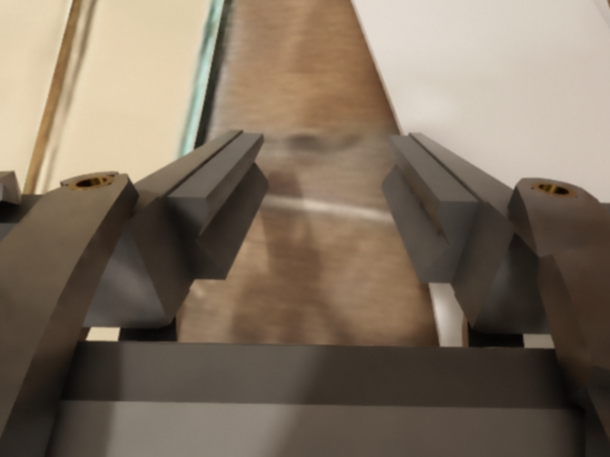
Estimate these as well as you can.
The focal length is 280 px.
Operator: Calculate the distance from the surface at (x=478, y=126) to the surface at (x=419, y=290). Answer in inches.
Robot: 2.6
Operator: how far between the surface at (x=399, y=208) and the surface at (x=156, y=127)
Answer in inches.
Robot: 5.0
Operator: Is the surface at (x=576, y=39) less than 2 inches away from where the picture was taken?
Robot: no
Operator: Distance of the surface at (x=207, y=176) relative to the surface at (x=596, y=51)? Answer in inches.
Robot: 5.6
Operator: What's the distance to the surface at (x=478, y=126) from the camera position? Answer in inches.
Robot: 4.0
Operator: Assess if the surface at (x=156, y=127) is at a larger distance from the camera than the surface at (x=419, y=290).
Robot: yes
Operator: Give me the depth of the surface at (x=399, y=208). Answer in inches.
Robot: 3.4
